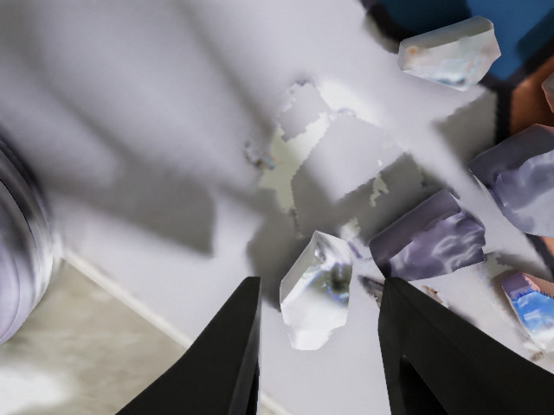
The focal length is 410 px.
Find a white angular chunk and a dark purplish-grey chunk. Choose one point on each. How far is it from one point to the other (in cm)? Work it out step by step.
White angular chunk: at (319, 273), depth ≈ 8.2 cm
Dark purplish-grey chunk: at (406, 247), depth ≈ 8.0 cm
Difference in the image plane ≈ 1.7 cm
Depth difference = 8.2 − 8.0 = 0.2 cm
Straight-line distance = √(difference in the image plane² + depth difference²) = √(1.7² + 0.2²) = 1.7 cm
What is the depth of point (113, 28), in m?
0.070
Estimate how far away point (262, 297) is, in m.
0.098
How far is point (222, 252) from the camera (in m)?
0.092
